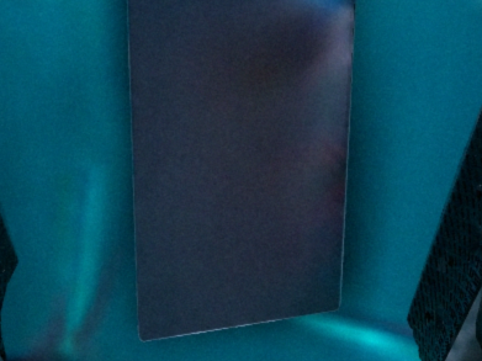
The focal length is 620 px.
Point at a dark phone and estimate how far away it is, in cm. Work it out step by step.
Location: (239, 95)
Opposite edges: (129, 92), (351, 85)
Size in the image = √((351 − 129)² + (92 − 85)²) = 222 px
Actual size ≈ 5.3 cm
Depth = focal length × actual size / size in the image = 620 × 5.3 / 222 = 14.8 cm
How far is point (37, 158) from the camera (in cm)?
16.9
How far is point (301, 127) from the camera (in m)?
0.15
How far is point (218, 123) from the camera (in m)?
0.15
